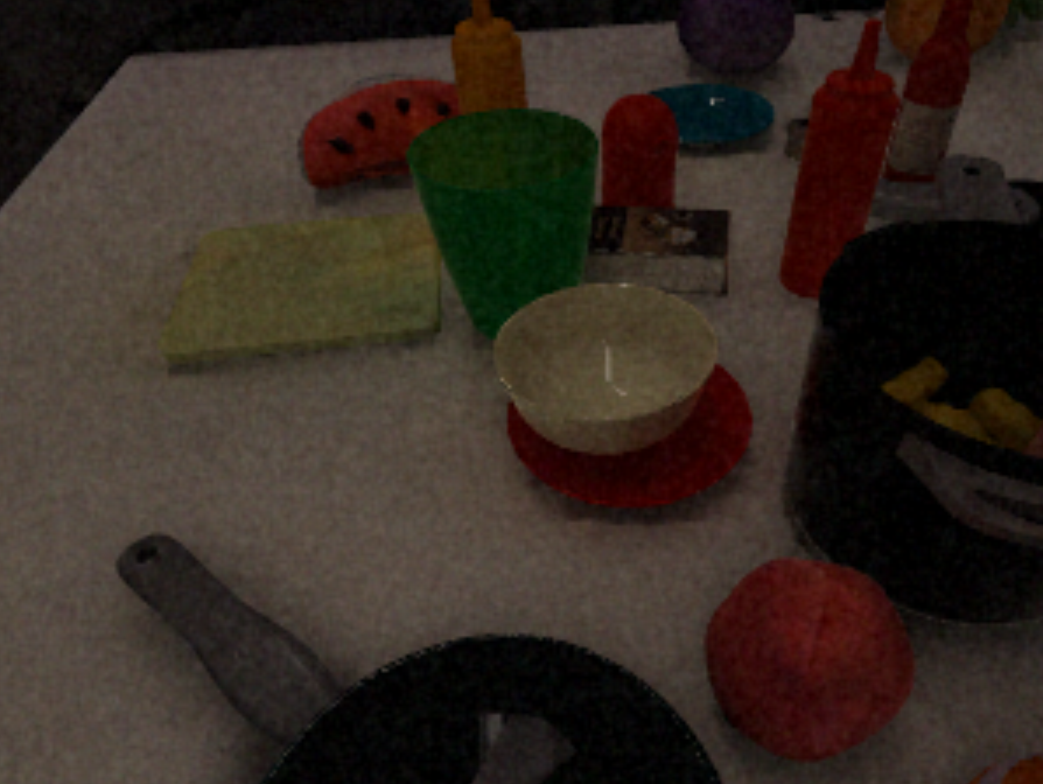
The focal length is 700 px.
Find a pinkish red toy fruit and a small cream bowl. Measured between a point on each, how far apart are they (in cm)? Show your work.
Pinkish red toy fruit: at (813, 691), depth ≈ 16.4 cm
Small cream bowl: at (621, 369), depth ≈ 29.0 cm
Gap in the image plane ≈ 10.4 cm
Depth gap = 29.0 - 16.4 = 12.6 cm
Distance = √(gap in the image plane² + depth gap²) = √(10.4² + 12.6²) = 16.3 cm
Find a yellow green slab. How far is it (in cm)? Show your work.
Position in the image: (267, 309)
Edges: (175, 299), (440, 272)
Size in pixels = √((440 - 175)² + (299 - 272)²) = 266 px
Actual size ≈ 12.6 cm
Distance = focal length × actual size / size in pixels = 700 × 12.6 / 266 = 33.2 cm
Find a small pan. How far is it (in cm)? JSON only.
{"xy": [257, 670], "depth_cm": 19.0}
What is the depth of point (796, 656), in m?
0.164
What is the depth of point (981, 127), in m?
0.478
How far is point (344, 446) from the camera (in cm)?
28.1
